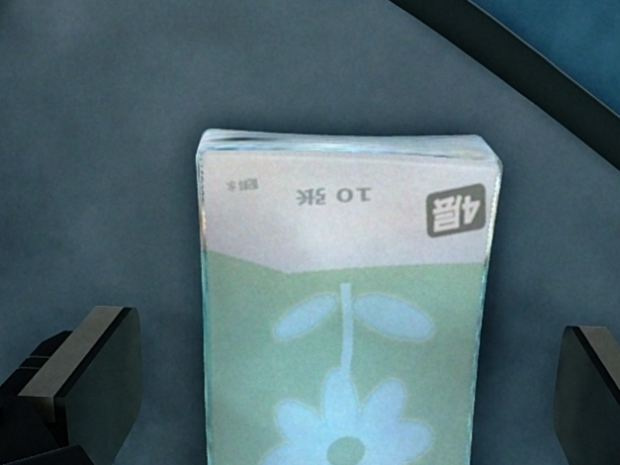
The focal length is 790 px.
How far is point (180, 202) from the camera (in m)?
0.16
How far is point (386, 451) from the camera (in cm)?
15.5
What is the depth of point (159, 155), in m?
0.16
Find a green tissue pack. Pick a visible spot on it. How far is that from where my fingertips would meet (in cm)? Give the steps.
Where the fingertips would meet: at (350, 355), depth ≈ 15.3 cm
Green tissue pack: at (358, 387), depth ≈ 15.0 cm
Ahead = object depth − fingertip depth = 15.0 − 15.3 = -0.3 cm
Right of the fingertips ≈ 0.2 cm
Down from the fingertips ≈ 0.6 cm
Total distance = √(ahead² + right² + down²) = √((-0.3)² + 0.2² + 0.6²) = 0.7 cm
